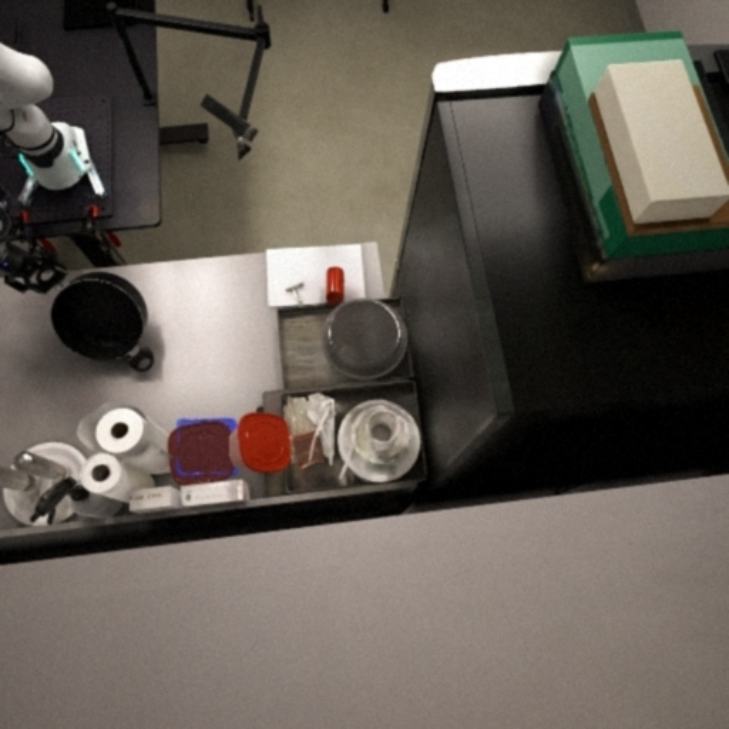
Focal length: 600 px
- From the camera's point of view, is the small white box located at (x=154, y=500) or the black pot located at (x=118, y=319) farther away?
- The black pot
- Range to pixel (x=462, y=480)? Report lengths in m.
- Approx. 1.7m
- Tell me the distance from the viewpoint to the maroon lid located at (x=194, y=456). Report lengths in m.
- Approx. 1.6m
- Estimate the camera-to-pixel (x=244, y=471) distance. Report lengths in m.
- Approx. 1.7m
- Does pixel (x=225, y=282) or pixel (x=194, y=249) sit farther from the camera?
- Pixel (x=194, y=249)
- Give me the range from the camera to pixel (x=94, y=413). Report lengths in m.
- Approx. 1.5m
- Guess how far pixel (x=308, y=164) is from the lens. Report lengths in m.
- Approx. 3.1m
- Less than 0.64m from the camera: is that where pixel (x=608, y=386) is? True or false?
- False
